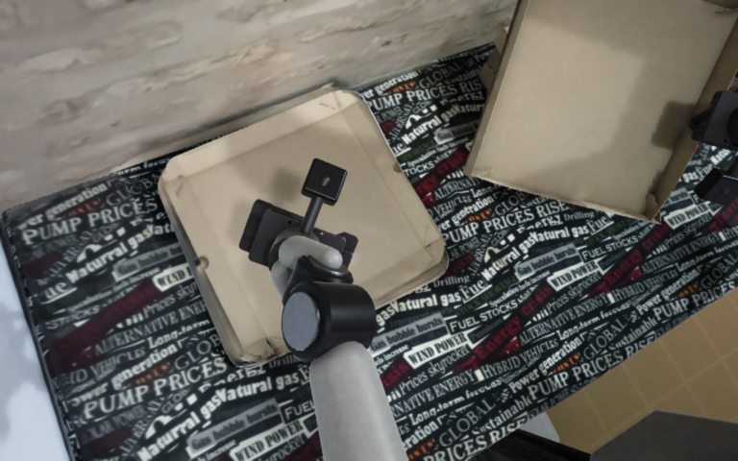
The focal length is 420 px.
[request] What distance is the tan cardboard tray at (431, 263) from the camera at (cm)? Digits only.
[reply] 80.1
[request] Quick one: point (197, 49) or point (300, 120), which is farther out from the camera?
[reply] point (300, 120)
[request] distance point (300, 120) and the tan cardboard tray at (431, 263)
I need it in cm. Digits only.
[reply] 38.7
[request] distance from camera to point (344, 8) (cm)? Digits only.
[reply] 70.8
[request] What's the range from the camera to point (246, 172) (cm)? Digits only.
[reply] 81.4
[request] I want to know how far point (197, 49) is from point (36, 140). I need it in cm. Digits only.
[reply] 29.4
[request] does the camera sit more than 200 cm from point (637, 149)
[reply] No.
